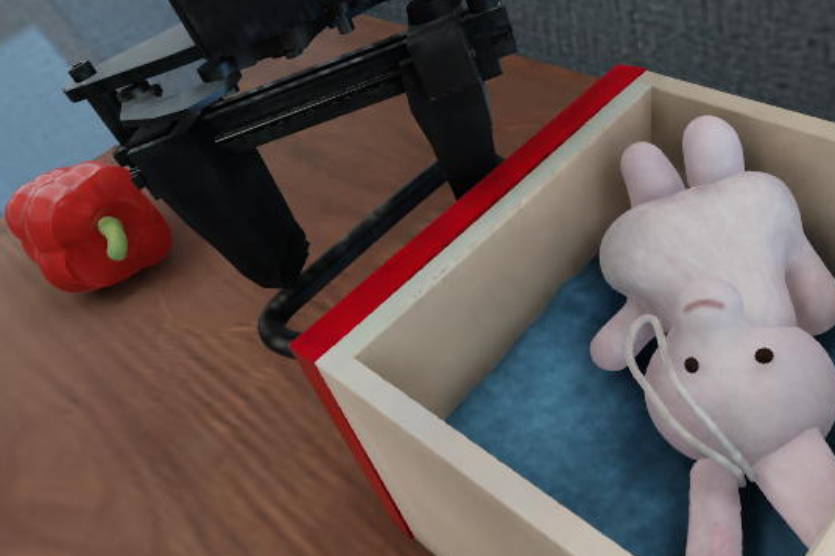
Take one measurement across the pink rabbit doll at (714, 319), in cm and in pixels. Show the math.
True size ≈ 9.2 cm
Opposite edges: (644, 141), (804, 544)
Size in pixels = √((804 − 644)² + (544 − 141)²) = 434 px
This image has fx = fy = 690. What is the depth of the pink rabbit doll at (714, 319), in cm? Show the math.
Depth = focal length × true size / size in pixels = 690 × 9.2 / 434 = 14.6 cm
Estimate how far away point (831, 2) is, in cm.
24.8
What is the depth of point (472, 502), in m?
0.12
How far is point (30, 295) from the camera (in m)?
0.30
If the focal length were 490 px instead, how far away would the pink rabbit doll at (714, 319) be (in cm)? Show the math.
Depth = focal length × true size / size in pixels = 490 × 9.2 / 434 = 10.4 cm
